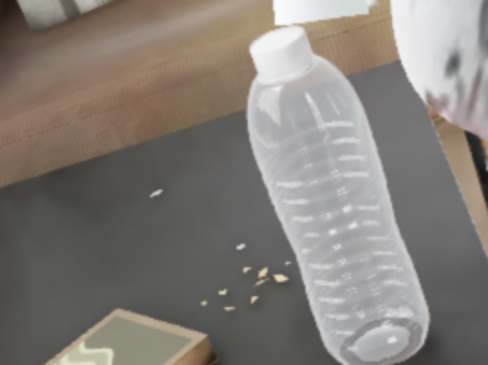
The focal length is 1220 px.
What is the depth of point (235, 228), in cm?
88.9
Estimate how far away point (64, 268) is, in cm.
93.0
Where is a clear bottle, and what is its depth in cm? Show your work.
Position in the image: (366, 322)
Endpoints: (285, 233), (390, 198)
Size in pixels = √((390 - 285)² + (233 - 198)²) = 111 px
True size ≈ 5.8 cm
Depth = focal length × true size / size in pixels = 1220 × 5.8 / 111 = 63.7 cm
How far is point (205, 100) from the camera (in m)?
1.200
